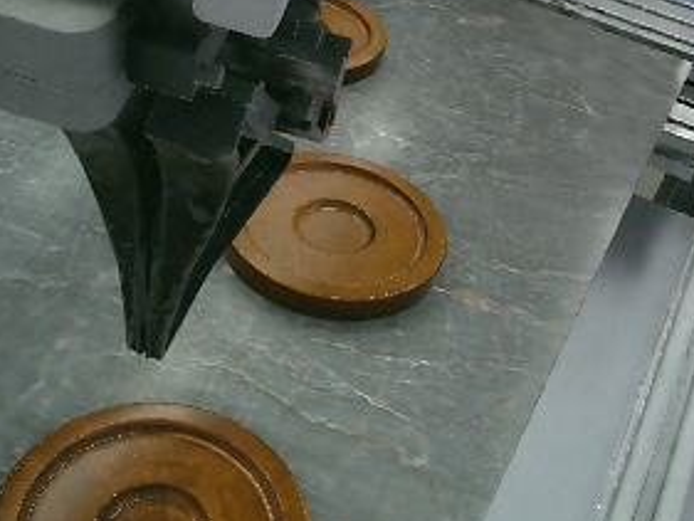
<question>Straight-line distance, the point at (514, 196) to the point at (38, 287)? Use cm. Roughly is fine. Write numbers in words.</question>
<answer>Twenty-six centimetres.</answer>
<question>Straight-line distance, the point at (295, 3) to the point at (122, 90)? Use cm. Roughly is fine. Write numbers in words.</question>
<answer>Eight centimetres.</answer>
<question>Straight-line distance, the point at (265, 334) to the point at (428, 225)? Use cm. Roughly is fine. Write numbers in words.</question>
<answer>Ten centimetres.</answer>
